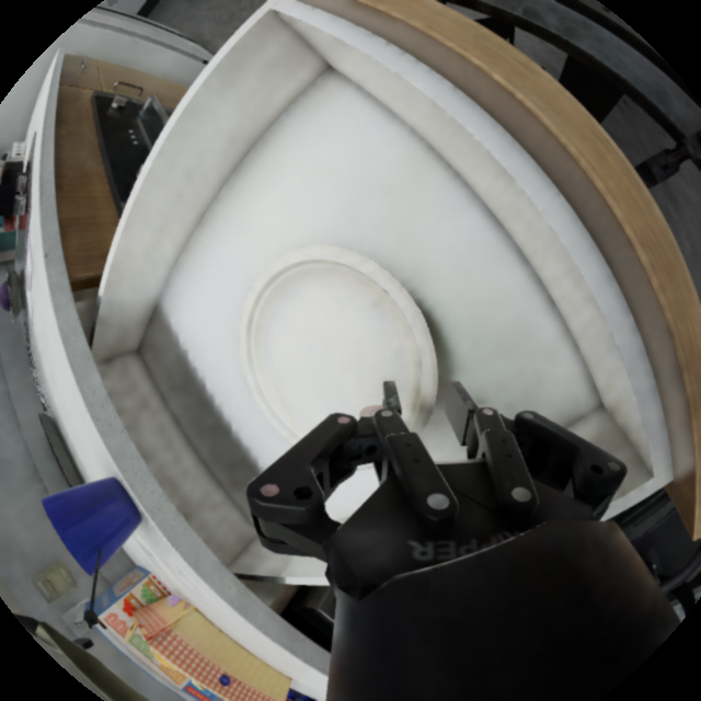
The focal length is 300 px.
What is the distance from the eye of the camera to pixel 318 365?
0.781 feet

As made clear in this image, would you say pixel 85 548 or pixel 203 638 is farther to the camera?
pixel 203 638

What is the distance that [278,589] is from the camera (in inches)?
10.19

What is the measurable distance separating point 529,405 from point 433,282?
0.395ft

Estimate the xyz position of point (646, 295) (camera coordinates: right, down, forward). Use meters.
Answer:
(0.100, -0.019, 0.062)

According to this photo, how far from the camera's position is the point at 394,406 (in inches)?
5.29

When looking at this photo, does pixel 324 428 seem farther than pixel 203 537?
No

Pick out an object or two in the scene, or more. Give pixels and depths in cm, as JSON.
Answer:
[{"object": "dark round pan", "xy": [75, 479], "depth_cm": 35.4}, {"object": "blue plastic cup", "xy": [87, 525], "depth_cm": 13.4}]

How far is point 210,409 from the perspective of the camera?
13.77 inches

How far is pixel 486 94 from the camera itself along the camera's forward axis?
71mm

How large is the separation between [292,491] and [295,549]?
0.075ft

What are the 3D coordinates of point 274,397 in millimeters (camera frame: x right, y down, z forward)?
(-70, 43, 264)

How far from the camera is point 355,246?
219mm

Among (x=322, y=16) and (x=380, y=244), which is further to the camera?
(x=380, y=244)

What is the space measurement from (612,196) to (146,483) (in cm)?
33.8

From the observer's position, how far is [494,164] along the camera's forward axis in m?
0.10

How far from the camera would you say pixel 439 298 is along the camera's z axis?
20.4 cm

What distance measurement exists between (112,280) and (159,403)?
0.739 ft
